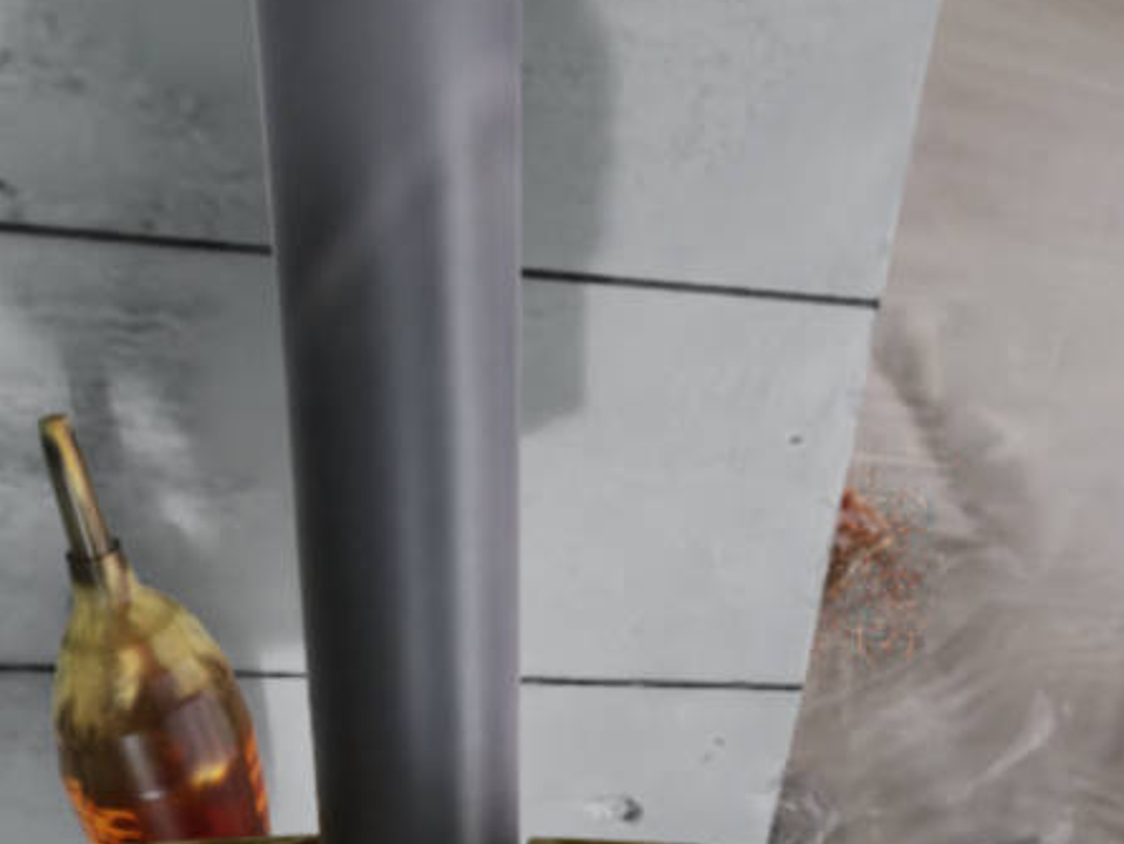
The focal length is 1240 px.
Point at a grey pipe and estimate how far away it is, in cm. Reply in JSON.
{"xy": [380, 190], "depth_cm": 13.2}
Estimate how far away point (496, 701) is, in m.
0.165
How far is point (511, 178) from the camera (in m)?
0.141
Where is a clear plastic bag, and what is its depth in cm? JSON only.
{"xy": [1014, 759], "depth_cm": 60.1}
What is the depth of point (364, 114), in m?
0.129
